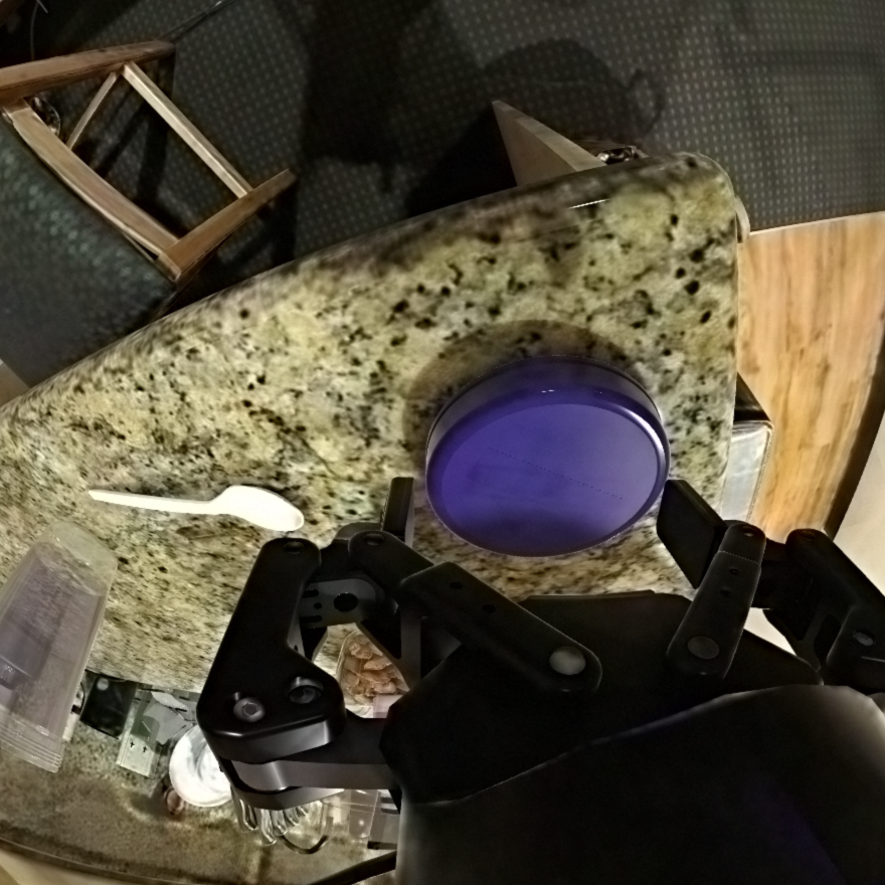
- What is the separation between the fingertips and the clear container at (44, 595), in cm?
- about 33.5 centimeters
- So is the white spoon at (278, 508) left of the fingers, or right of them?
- left
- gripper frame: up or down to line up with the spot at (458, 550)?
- down
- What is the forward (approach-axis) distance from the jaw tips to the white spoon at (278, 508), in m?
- about 0.074 meters
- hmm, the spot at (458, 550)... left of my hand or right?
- left
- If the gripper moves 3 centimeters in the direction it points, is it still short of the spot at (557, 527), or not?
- yes
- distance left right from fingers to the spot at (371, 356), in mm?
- left by 64 millimeters
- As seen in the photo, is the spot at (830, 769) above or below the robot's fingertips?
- below
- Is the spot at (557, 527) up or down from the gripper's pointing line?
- down
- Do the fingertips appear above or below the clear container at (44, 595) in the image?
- above
